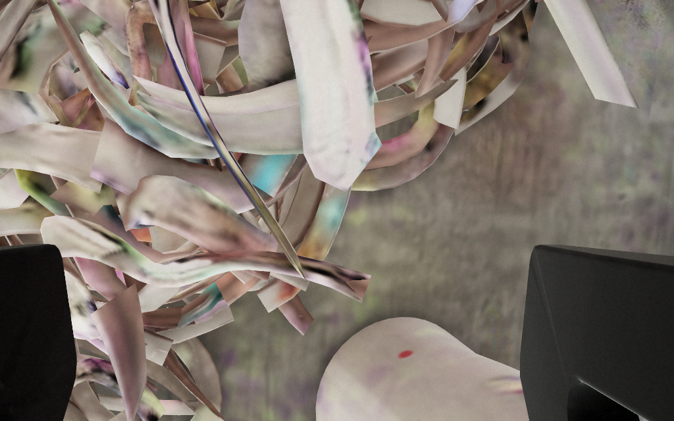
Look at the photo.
So how far away from us is the point at [189, 349] in this picture? Report lengths in centimeters. Just the number. -> 29.0
So how far away from us is the point at [60, 412] in this picture? Report lengths in centimeters. Just the number. -> 7.1
So how far away from us is the point at [12, 354] in this picture? Report lengths in centimeters. Just the number. -> 6.1
So how far away from us is the point at [20, 400] in this picture? Report lengths in centimeters. Just the number. -> 6.2
